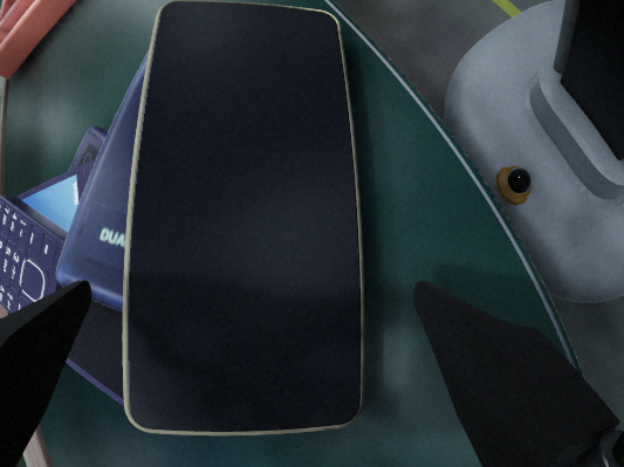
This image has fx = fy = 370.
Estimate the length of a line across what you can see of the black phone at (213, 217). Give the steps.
Physical size ≈ 6.8 cm
Opposite edges: (127, 217), (360, 217)
Apparent size = 360 - 127 = 233 px
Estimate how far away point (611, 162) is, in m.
0.342
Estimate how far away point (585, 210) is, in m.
0.407
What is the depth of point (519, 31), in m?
0.504
